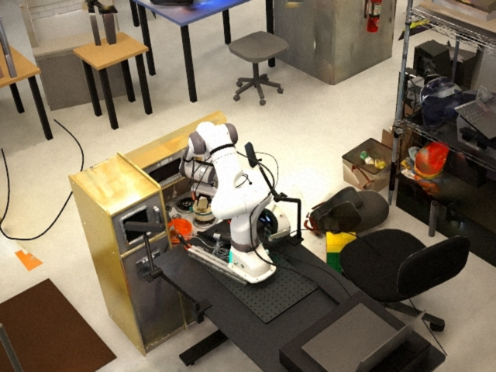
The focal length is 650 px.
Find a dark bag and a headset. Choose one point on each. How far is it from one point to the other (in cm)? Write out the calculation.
Dark bag: at (349, 216), depth ≈ 383.3 cm
Headset: at (280, 229), depth ≈ 296.1 cm
Difference in the image plane ≈ 44.8 cm
Depth difference = 383.3 - 296.1 = 87.2 cm
Total distance = √(difference in the image plane² + depth difference²) = √(44.8² + 87.2²) = 98.0 cm
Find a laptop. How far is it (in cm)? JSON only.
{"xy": [362, 328], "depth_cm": 253.3}
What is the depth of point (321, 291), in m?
2.83
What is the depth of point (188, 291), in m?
2.87
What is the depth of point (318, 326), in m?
2.57
